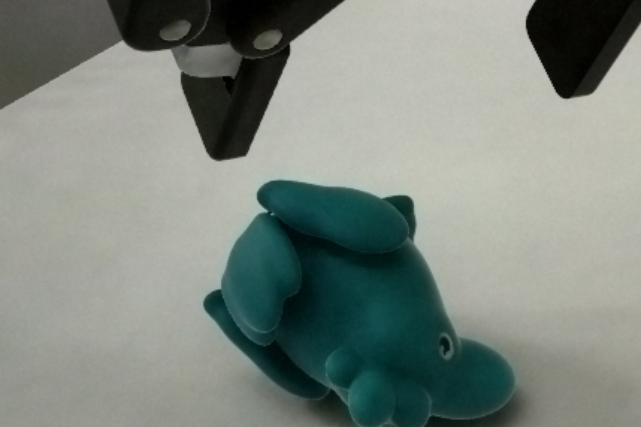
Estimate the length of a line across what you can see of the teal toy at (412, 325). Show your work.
True size ≈ 7.6 cm
Opposite edges: (237, 239), (515, 376)
Size in pixels = sqrt((515 - 237)^2 + (376 - 239)^2) = 310 px
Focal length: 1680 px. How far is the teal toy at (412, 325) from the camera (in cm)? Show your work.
Depth = focal length * true size / size in pixels = 1680 * 7.6 / 310 = 41.2 cm
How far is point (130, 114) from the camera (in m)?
0.591
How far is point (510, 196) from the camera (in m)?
0.527
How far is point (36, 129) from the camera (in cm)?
58.2
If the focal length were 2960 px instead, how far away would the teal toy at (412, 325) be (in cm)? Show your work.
Depth = focal length * true size / size in pixels = 2960 * 7.6 / 310 = 72.6 cm
